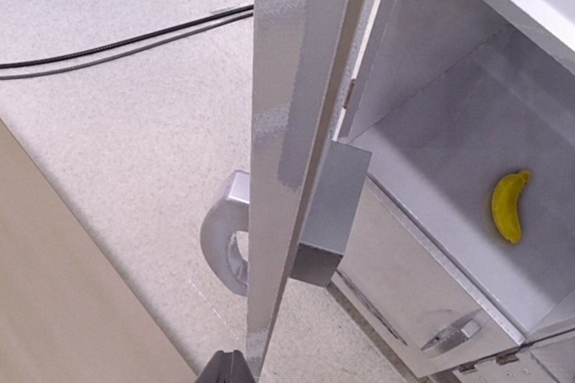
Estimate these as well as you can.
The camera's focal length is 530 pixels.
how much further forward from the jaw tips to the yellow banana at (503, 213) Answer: About 27.5 cm.
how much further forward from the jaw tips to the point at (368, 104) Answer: About 33.7 cm.
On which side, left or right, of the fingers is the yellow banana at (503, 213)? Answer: Right.
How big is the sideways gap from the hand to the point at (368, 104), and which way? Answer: 10.8 cm right.
